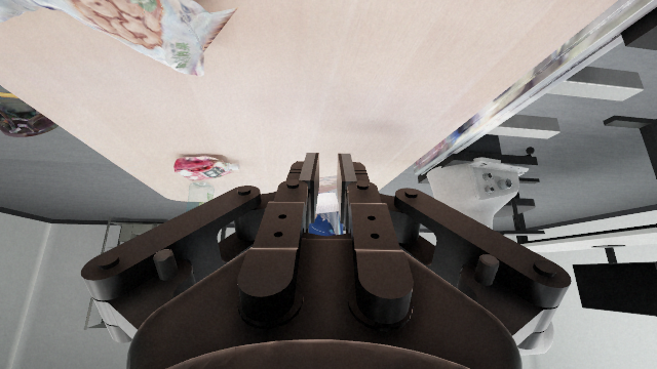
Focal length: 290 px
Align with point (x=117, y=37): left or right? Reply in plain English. Point (x=117, y=37) is positioned to the gripper's left.
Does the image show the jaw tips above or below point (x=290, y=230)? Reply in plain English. The jaw tips appear above point (x=290, y=230) in the image.
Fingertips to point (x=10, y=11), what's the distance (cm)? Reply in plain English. The separation between the fingertips and point (x=10, y=11) measures 33.4cm.
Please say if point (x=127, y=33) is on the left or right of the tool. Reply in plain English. Measured against the claw, point (x=127, y=33) lies left.
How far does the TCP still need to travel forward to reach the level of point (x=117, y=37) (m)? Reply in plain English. The forward offset of point (x=117, y=37) from the gripper's fingertips along the gripper's pointing direction is 0.162m.
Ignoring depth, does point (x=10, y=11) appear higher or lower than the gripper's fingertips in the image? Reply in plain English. In the image, point (x=10, y=11) appears higher than the gripper's fingertips.
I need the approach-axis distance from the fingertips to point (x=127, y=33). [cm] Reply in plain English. The along-axis distance from the fingertips to point (x=127, y=33) works out to 15.5cm.
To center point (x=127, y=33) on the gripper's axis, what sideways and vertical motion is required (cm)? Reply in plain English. To line the gripper up with point (x=127, y=33) in its own frame, it should move 18.2cm left and 6.8cm up.
